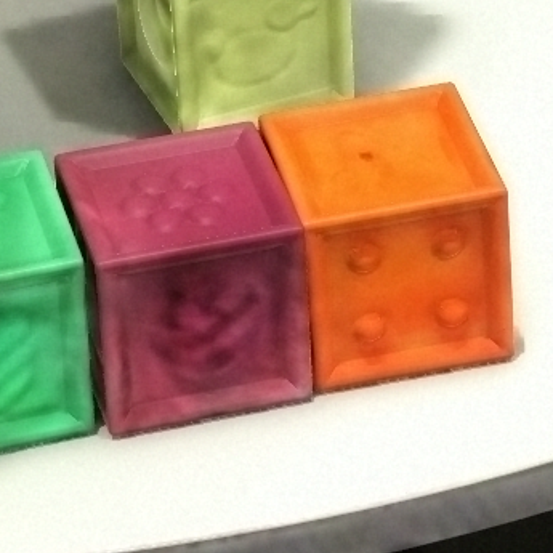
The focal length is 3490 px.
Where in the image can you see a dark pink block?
(204,234)

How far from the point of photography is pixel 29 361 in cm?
87.7

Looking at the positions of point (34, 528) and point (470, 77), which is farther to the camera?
point (470, 77)

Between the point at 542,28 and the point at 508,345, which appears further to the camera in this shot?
the point at 542,28

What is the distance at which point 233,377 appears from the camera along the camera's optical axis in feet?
2.926

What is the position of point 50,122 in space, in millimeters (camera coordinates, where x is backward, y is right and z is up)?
(-1015, -66, 45)

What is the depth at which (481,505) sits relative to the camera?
873 millimetres

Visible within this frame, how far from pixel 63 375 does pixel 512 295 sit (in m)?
0.117

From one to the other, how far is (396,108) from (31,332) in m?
0.117

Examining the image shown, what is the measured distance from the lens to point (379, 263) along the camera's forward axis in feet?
2.903

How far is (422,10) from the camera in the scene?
105.8 centimetres

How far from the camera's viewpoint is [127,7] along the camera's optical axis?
1024 mm

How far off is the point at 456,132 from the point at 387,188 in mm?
29

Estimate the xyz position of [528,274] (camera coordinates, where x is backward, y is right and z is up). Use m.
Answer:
(-0.941, 0.068, 0.000)

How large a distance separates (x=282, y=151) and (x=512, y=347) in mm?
79

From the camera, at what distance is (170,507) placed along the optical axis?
0.866 meters

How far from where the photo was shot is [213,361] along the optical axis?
0.886m

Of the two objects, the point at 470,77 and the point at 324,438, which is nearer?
the point at 324,438

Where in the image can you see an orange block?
[431, 222]
